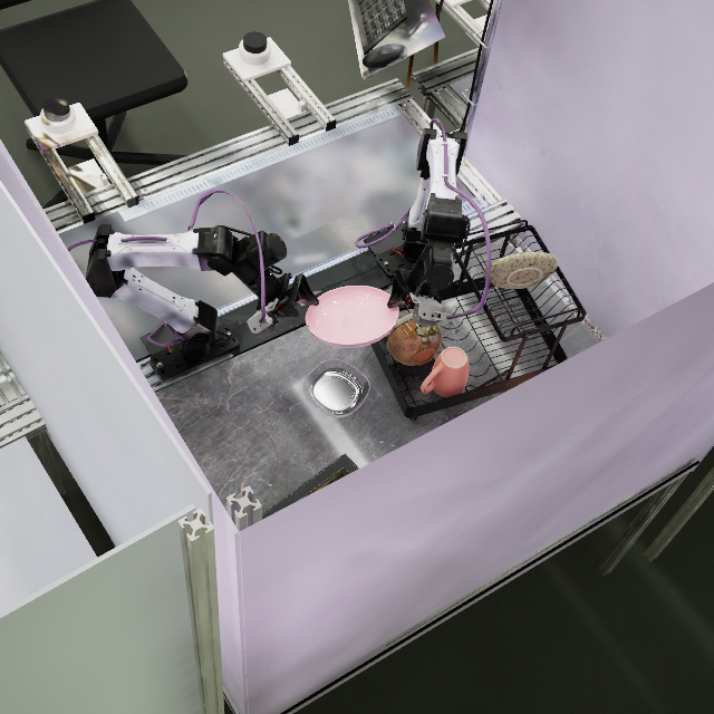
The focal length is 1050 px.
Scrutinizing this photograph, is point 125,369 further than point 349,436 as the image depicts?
No

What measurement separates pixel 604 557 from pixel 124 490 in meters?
1.76

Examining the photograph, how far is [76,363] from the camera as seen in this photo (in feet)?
5.10

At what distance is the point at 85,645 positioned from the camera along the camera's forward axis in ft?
4.25

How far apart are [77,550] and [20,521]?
13.6 centimetres

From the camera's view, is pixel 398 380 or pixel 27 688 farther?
pixel 398 380

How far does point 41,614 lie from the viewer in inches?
45.35

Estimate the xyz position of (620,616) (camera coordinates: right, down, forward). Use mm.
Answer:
(744, 731, 2953)

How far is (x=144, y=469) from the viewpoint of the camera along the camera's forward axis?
4.842 ft

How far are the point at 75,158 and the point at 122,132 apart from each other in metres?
0.21

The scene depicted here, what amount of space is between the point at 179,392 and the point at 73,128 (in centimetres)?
82.1

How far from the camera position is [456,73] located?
9.857ft

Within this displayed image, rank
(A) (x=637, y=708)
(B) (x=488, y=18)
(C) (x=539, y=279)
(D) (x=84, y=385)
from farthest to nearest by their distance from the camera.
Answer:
(A) (x=637, y=708), (B) (x=488, y=18), (C) (x=539, y=279), (D) (x=84, y=385)

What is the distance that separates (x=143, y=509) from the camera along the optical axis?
1.65 m

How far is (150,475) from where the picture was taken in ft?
4.80

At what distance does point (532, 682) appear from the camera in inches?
111.28

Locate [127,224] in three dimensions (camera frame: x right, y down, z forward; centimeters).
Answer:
(-56.5, -32.6, 258.4)
